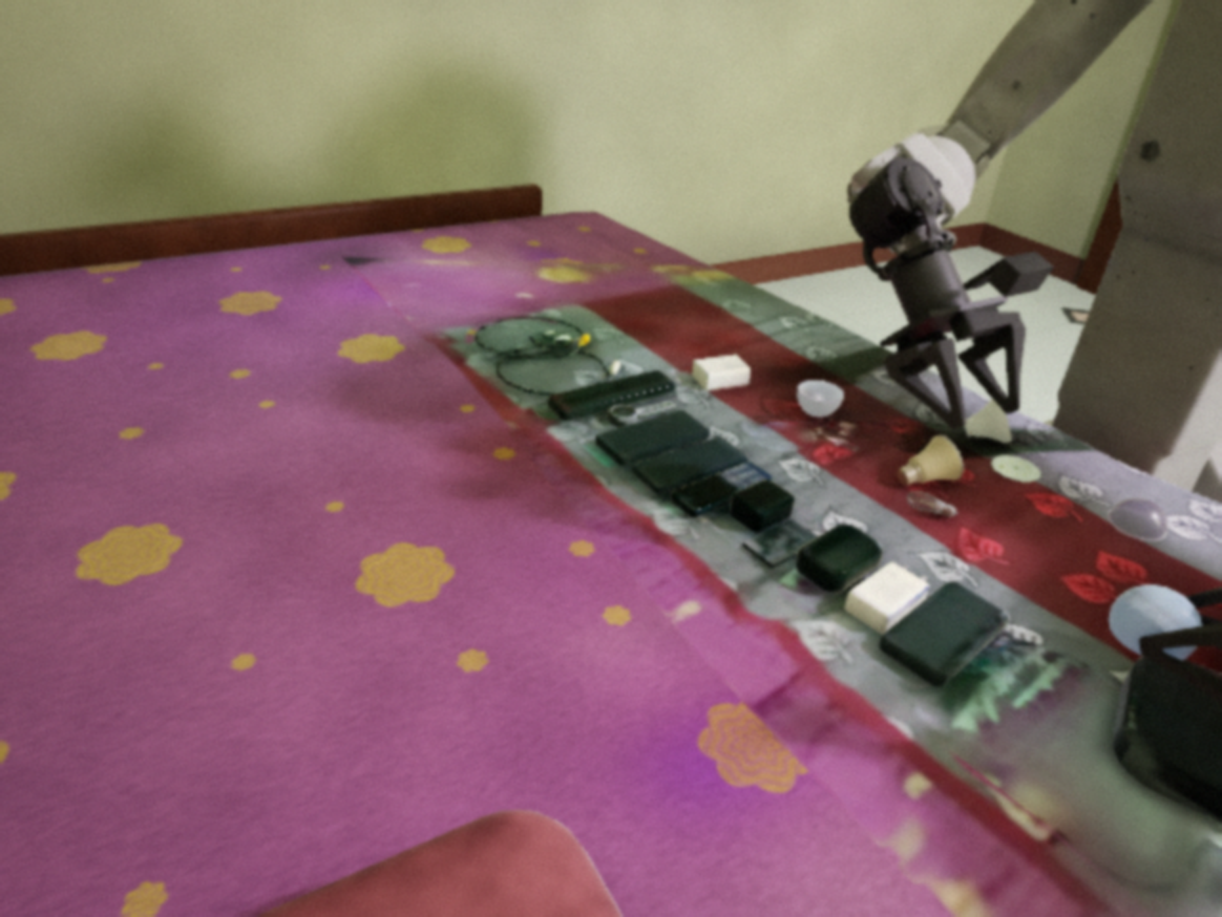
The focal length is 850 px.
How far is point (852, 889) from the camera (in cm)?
57.2
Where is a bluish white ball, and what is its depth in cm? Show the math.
Location: (1144, 619)
Edge pixels: (1138, 586), (1159, 631)
Size in pixels = √((1159 − 1138)² + (631 − 586)²) = 50 px
Real size ≈ 3.9 cm
Distance = focal length × real size ÷ size in pixels = 850 × 3.9 ÷ 50 = 66.3 cm
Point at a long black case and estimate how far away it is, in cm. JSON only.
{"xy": [657, 384], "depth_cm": 112.7}
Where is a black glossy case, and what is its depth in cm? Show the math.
Location: (848, 543)
Edge pixels: (823, 533), (855, 581)
Size in pixels = √((855 − 823)² + (581 − 533)²) = 58 px
Real size ≈ 5.8 cm
Distance = focal length × real size ÷ size in pixels = 850 × 5.8 ÷ 58 = 85.0 cm
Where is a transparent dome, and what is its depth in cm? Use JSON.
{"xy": [1150, 520], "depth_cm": 92.2}
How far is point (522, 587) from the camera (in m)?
0.81
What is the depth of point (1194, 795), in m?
0.63
